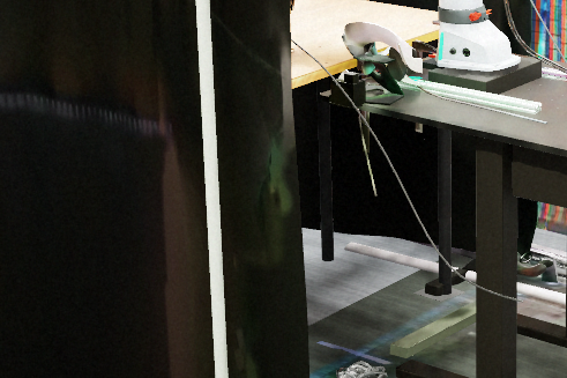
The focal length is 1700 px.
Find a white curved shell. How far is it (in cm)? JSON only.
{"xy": [357, 35], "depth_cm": 416.5}
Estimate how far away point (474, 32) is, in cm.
426.9
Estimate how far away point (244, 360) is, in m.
4.123
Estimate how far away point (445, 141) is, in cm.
504.1
